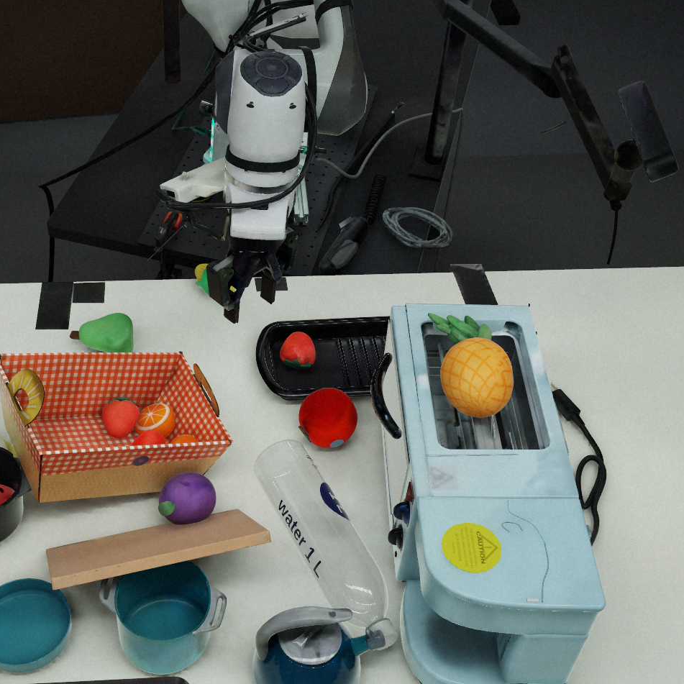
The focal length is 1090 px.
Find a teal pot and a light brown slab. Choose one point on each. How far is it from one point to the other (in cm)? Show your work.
Teal pot: at (167, 626), depth ≈ 130.5 cm
Light brown slab: at (75, 563), depth ≈ 125.7 cm
Offset across the image ≈ 13.3 cm
Depth offset = 130.5 - 125.7 = 4.8 cm
Total distance = sqrt(offset across the image^2 + depth offset^2) = sqrt(13.3^2 + 4.8^2) = 14.1 cm
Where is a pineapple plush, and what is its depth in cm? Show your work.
Location: (490, 388)
Edge pixels: (441, 379), (511, 365)
Span in the image = sqrt((511 - 441)^2 + (379 - 365)^2) = 71 px
True span ≈ 8.2 cm
Depth = focal length * true span / span in the image = 1090 * 8.2 / 71 = 125.9 cm
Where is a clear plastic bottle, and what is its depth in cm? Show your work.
Location: (314, 539)
Edge pixels: (269, 445), (374, 621)
Span in the image = sqrt((374 - 269)^2 + (621 - 445)^2) = 205 px
True span ≈ 26.5 cm
Depth = focal length * true span / span in the image = 1090 * 26.5 / 205 = 140.9 cm
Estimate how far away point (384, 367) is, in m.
1.359
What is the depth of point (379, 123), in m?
2.159
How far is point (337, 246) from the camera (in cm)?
184.0
